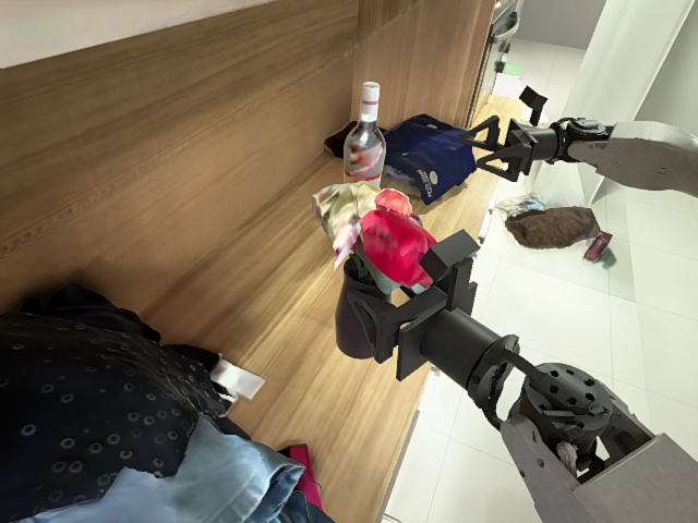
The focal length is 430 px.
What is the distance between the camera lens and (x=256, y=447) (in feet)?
1.244

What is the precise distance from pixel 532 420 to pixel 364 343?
0.691 ft

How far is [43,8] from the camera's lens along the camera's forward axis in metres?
0.110

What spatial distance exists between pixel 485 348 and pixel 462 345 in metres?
0.019

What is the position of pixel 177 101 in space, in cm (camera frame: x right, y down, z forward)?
(-24.8, -23.1, 61.9)

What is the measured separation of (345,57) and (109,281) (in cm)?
80.1

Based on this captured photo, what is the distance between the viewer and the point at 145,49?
1.781ft

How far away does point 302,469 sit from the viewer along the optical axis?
390 mm

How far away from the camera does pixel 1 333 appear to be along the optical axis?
0.408 m

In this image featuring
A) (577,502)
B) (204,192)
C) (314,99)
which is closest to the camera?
(577,502)

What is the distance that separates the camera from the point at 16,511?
0.287 m

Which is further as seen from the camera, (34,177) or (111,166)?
(111,166)

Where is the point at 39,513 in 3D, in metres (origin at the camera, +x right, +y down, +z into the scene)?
(-0.209, 0.171, 0.289)

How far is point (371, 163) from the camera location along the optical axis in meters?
0.768

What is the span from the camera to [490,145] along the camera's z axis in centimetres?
83.6

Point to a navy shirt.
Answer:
[442,163]

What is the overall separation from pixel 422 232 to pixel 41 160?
41.8 centimetres

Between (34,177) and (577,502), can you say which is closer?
(577,502)
